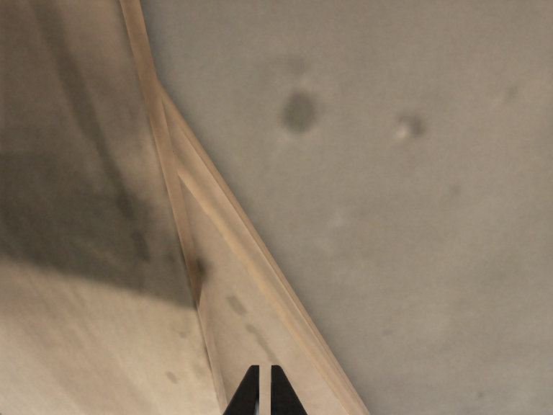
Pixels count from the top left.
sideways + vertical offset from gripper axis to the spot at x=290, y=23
In the wrist camera view, aligning the jaws with the spot at x=290, y=23 takes a move of 8 mm right and 113 mm up.

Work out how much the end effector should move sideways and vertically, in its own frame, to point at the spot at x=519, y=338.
To line the gripper up with the spot at x=519, y=338 in its own frame, it should move 133 mm right and 20 mm down.

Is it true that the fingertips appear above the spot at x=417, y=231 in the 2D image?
No.

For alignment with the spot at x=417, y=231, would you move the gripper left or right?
For alignment with the spot at x=417, y=231, the direction of travel is right.

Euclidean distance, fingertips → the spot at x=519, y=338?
The separation between the fingertips and the spot at x=519, y=338 measures 141 mm.

